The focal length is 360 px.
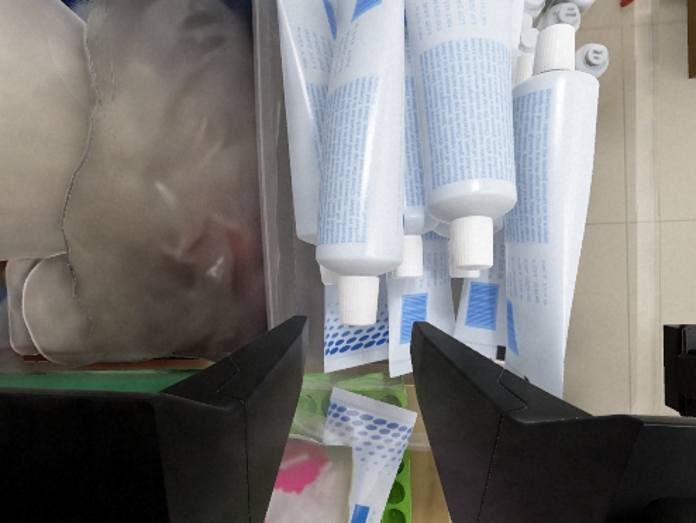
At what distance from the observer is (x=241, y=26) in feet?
0.729

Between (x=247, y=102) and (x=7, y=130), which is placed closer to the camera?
(x=7, y=130)

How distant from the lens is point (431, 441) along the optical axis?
0.282 feet

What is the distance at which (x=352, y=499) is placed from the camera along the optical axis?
21.5cm

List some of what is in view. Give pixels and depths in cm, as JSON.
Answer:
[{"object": "white tube", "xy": [364, 144], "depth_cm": 13.8}]

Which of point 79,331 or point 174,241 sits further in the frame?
point 79,331

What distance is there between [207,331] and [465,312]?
0.549ft

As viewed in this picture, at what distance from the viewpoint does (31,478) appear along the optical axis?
0.119 feet

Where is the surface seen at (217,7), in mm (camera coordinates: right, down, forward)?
(-77, -149, 215)

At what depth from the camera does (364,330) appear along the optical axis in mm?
220

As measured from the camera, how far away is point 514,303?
17.4 centimetres

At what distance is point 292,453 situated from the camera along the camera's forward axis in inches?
5.85

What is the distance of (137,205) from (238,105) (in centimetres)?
8.3

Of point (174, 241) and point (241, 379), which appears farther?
point (174, 241)

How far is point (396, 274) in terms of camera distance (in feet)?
0.576

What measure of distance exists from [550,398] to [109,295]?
246 mm

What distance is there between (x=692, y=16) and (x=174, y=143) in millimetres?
1570

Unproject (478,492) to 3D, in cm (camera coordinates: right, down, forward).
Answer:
(2.3, 4.1, 6.4)
